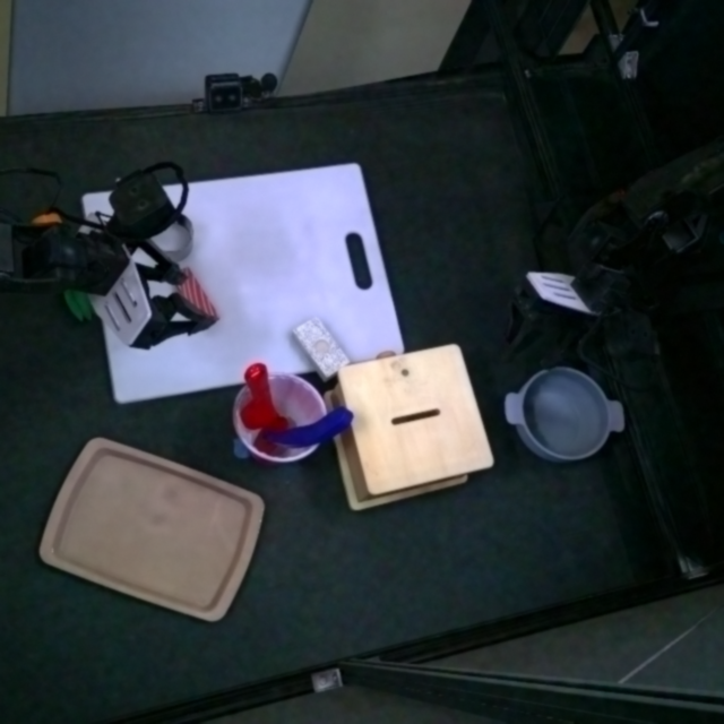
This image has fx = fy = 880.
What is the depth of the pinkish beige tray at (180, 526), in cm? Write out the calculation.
True size ~ 22.7 cm
Edge pixels: (57, 494), (248, 564)
Size in pixels = sqrt((248 - 57)**2 + (564 - 494)**2) = 203 px
Depth = focal length * true size / size in pixels = 880 * 22.7 / 203 = 98.4 cm
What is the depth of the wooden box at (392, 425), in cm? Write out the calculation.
True size ~ 18.3 cm
Edge pixels: (333, 441), (477, 403)
Size in pixels = sqrt((477 - 333)**2 + (441 - 403)**2) = 149 px
Depth = focal length * true size / size in pixels = 880 * 18.3 / 149 = 108.1 cm
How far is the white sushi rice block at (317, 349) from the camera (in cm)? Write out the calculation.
True size ~ 4.1 cm
Edge pixels: (306, 358), (333, 338)
Size in pixels = sqrt((333 - 306)**2 + (358 - 338)**2) = 34 px
Depth = focal length * true size / size in pixels = 880 * 4.1 / 34 = 106.1 cm
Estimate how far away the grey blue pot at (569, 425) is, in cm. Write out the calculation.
True size ~ 11.9 cm
Edge pixels: (536, 374), (594, 453)
Size in pixels = sqrt((594 - 536)**2 + (453 - 374)**2) = 98 px
Depth = focal length * true size / size in pixels = 880 * 11.9 / 98 = 106.9 cm
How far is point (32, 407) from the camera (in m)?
1.02
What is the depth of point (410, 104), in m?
1.24
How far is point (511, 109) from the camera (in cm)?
127.2
